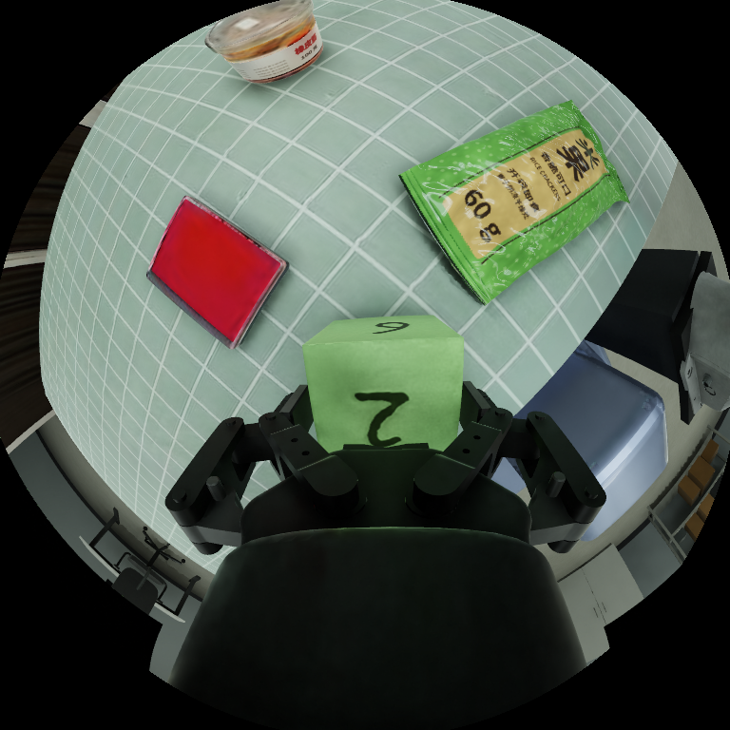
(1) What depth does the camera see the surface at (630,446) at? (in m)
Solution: Approx. 0.17 meters
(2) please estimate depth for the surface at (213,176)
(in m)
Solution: Approx. 0.15 meters
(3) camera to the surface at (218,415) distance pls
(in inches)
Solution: Approx. 8 inches
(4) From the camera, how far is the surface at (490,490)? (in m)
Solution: Approx. 0.06 meters
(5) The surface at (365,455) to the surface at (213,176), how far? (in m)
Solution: Approx. 0.23 meters
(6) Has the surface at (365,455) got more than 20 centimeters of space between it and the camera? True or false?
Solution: False
